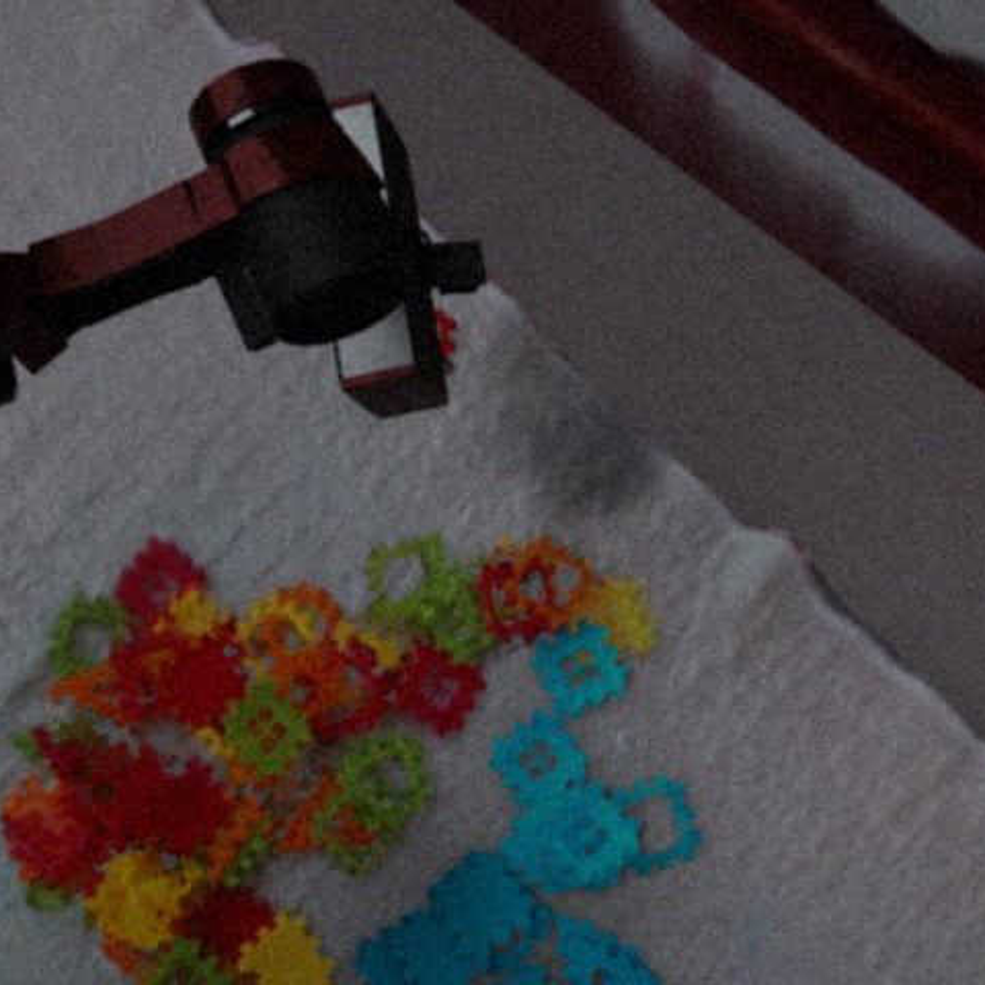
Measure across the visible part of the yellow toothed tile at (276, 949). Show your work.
Actual size ~ 4.9 cm
Edge pixels: (238, 949), (316, 949)
Size in pixels = 316 - 238 = 78 px
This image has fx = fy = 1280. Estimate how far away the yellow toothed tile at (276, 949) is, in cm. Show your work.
Distance from the camera = focal length * actual size / size in pixels = 1280 * 4.9 / 78 = 80.4 cm
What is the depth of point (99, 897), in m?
0.826
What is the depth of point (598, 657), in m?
0.828
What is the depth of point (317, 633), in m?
0.850
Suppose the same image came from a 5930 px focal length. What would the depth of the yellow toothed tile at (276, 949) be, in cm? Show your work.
Distance from the camera = focal length * actual size / size in pixels = 5930 * 4.9 / 78 = 372.5 cm
